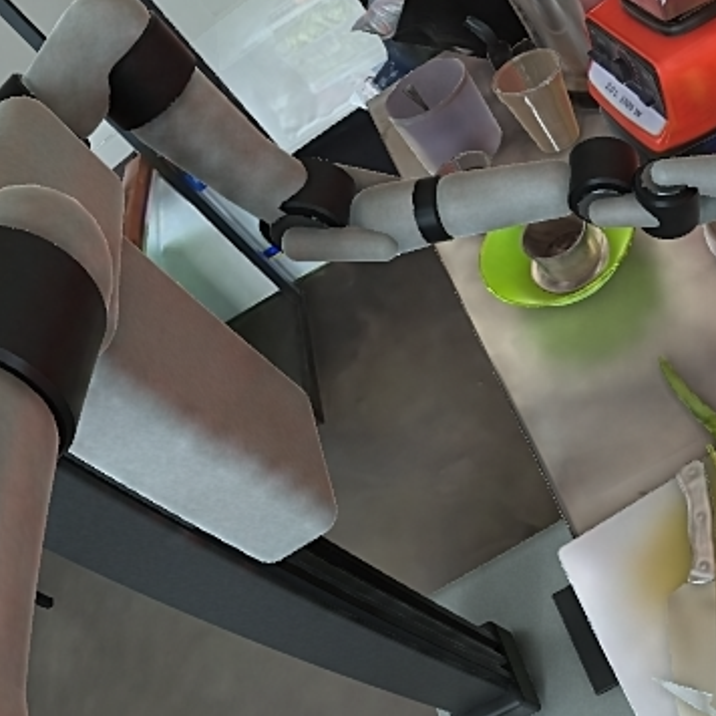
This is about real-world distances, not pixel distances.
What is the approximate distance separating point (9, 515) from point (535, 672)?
114.2 cm

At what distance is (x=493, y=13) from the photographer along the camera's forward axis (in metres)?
1.062

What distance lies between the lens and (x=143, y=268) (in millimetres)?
600

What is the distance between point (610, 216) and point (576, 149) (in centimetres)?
7.4

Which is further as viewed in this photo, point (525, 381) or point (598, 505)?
point (525, 381)

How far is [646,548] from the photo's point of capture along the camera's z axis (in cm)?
61.1

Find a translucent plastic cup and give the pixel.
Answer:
[552, 119]

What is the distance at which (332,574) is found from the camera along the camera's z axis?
2.801ft

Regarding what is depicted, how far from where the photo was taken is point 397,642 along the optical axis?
91.4 cm

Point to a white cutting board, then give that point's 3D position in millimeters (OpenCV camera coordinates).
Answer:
[634,594], at (224, 196, 596)

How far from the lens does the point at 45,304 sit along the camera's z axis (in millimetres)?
285

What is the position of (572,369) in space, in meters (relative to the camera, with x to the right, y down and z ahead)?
(0.215, 0.010, 0.766)

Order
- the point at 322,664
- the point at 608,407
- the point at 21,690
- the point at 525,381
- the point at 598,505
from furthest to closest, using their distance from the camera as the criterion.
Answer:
the point at 322,664 > the point at 525,381 > the point at 608,407 > the point at 598,505 > the point at 21,690

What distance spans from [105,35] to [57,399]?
39.5 cm

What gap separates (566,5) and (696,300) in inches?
16.28

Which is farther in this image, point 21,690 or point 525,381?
point 525,381

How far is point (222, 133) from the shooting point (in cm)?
65.9

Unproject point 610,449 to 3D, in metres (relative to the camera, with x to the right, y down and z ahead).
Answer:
(0.232, 0.084, 0.692)

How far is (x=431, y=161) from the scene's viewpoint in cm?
103.8
